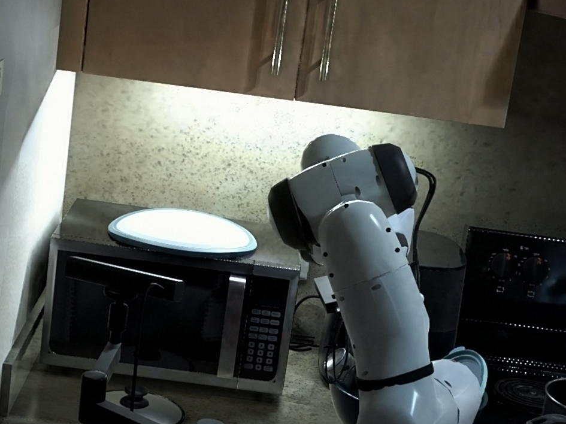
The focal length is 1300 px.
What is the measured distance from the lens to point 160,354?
2501mm

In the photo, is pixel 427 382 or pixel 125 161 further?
pixel 125 161

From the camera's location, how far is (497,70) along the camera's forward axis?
2463 millimetres

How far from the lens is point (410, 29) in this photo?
244.3 cm

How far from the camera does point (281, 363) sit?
8.235 ft

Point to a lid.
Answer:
[193, 241]

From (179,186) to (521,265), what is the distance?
2.458 ft

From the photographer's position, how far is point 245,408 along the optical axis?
2.50 m

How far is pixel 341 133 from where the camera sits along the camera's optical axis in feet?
9.17

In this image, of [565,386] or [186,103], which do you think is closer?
[565,386]

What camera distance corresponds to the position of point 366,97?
97.39 inches

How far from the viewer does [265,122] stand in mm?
2790

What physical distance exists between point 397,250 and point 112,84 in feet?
3.89

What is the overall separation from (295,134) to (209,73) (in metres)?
0.39

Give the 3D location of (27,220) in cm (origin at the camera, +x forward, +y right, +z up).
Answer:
(235.9, -46.6, -1.6)

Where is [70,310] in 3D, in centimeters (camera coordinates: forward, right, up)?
(247.9, -40.7, -18.9)

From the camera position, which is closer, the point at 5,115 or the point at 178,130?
the point at 5,115

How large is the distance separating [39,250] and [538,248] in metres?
1.03
